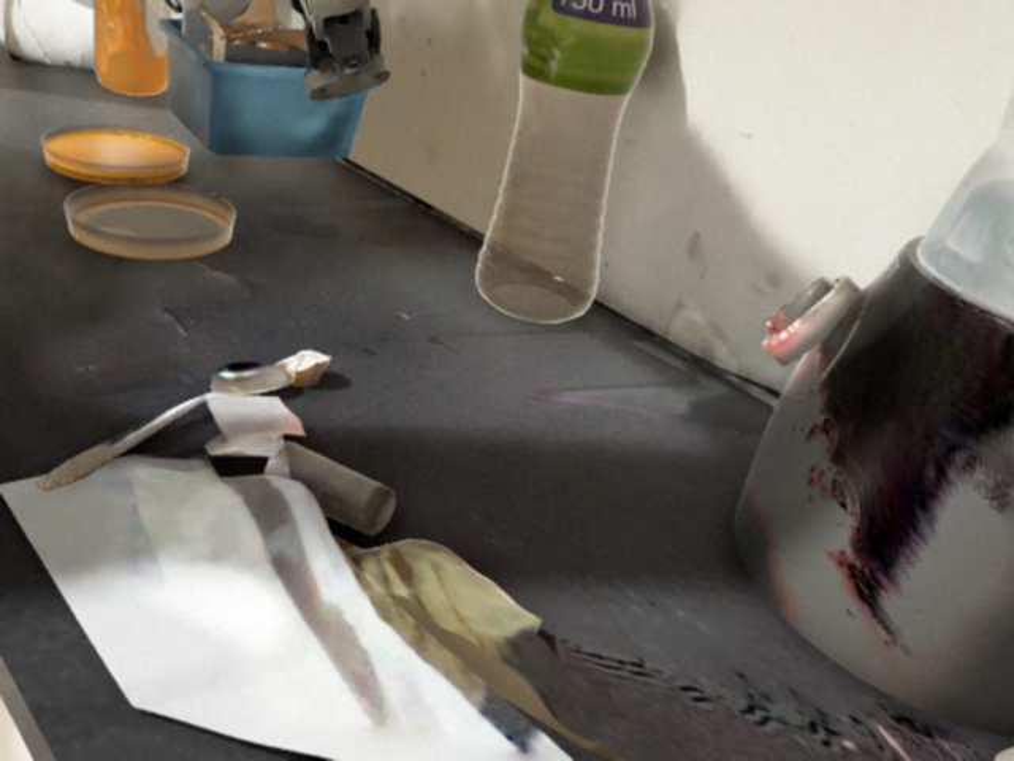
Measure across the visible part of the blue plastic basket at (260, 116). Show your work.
True size ≈ 16.2 cm
Opposite edges: (168, 75), (352, 144)
Size in pixels = √((352 − 168)² + (144 − 75)²) = 197 px
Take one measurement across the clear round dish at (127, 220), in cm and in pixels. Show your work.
True size ≈ 11.5 cm
Opposite edges: (68, 220), (234, 220)
Size in pixels = 234 − 68 = 166 px
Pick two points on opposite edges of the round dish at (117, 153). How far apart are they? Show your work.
True size ≈ 11.4 cm
Opposite edges: (44, 153), (189, 153)
Size in pixels = 189 − 44 = 145 px
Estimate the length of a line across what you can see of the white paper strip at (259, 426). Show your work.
True size ≈ 4.0 cm
Opposite edges: (217, 424), (302, 428)
Size in pixels = √((302 − 217)² + (428 − 424)²) = 85 px
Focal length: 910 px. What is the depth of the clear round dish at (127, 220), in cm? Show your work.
Depth = focal length × true size / size in pixels = 910 × 11.5 / 166 = 63.0 cm
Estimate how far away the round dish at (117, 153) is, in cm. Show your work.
Depth = focal length × true size / size in pixels = 910 × 11.4 / 145 = 71.5 cm
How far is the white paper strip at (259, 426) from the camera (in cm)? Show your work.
Depth = focal length × true size / size in pixels = 910 × 4.0 / 85 = 42.8 cm
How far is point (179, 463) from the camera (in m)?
0.41
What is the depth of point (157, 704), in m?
0.30
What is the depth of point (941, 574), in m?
0.34
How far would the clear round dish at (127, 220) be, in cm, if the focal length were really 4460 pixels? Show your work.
Depth = focal length × true size / size in pixels = 4460 × 11.5 / 166 = 309.0 cm
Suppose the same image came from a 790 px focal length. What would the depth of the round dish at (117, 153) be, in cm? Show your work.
Depth = focal length × true size / size in pixels = 790 × 11.4 / 145 = 62.1 cm
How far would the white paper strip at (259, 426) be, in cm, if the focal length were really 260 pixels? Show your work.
Depth = focal length × true size / size in pixels = 260 × 4.0 / 85 = 12.2 cm
